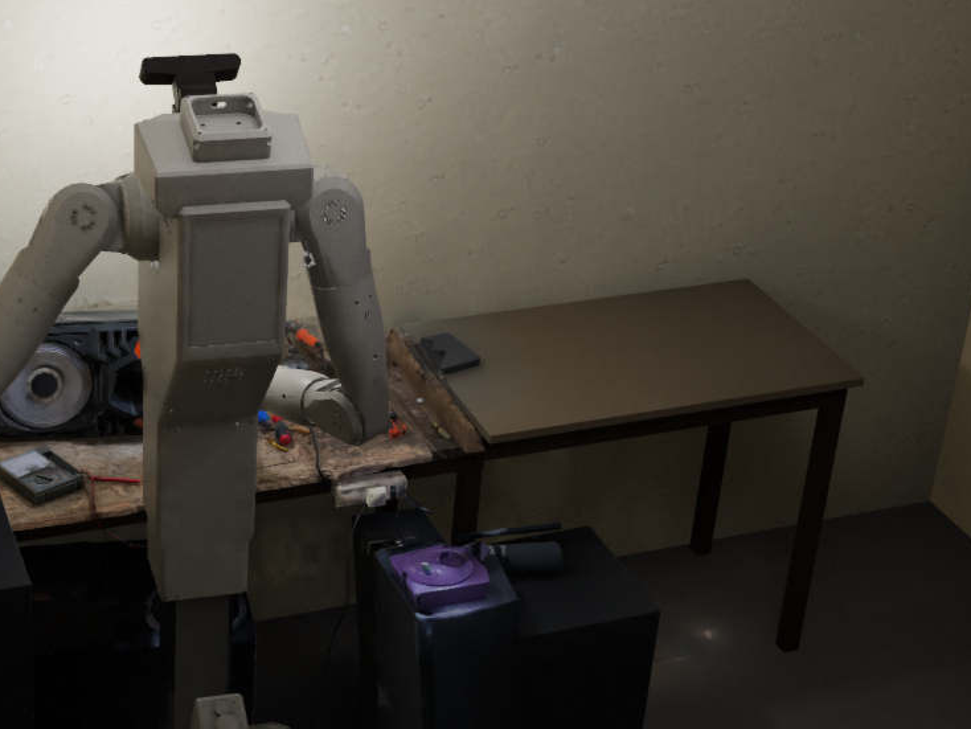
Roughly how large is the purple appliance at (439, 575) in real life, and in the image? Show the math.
Real size ≈ 17.7 cm
Endpoints: (401, 582), (485, 568)
Size in the image = √((485 - 401)² + (582 - 568)²) = 85 px
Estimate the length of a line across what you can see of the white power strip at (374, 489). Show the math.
Real size ≈ 16.4 cm
Endpoints: (331, 495), (407, 485)
Size in the image = √((407 - 331)² + (495 - 485)²) = 77 px
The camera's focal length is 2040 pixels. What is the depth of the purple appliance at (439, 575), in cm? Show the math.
Depth = focal length × real size / size in the image = 2040 × 17.7 / 85 = 424.8 cm
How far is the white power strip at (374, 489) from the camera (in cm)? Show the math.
Depth = focal length × real size / size in the image = 2040 × 16.4 / 77 = 434.5 cm
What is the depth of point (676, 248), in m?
4.994
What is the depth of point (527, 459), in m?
5.140
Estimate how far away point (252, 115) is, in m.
3.348
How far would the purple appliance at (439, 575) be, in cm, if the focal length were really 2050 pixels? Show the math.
Depth = focal length × real size / size in the image = 2050 × 17.7 / 85 = 426.9 cm
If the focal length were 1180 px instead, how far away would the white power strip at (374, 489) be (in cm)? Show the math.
Depth = focal length × real size / size in the image = 1180 × 16.4 / 77 = 251.3 cm
